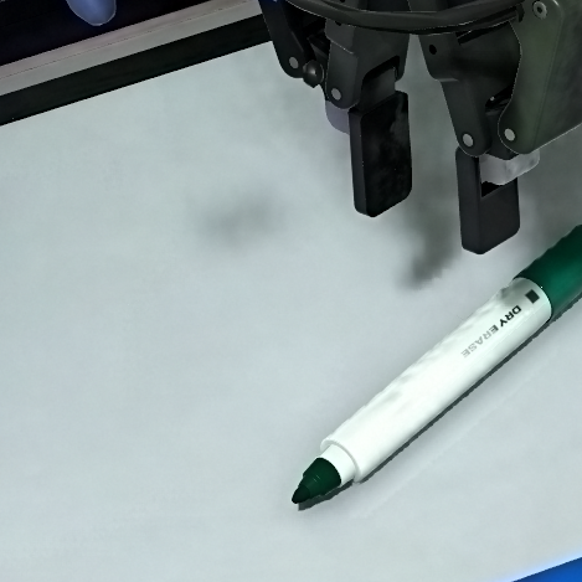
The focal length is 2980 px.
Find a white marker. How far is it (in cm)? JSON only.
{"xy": [528, 305], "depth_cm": 100.5}
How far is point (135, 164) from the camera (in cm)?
115.1
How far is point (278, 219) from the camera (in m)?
1.10
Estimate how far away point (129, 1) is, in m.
1.34
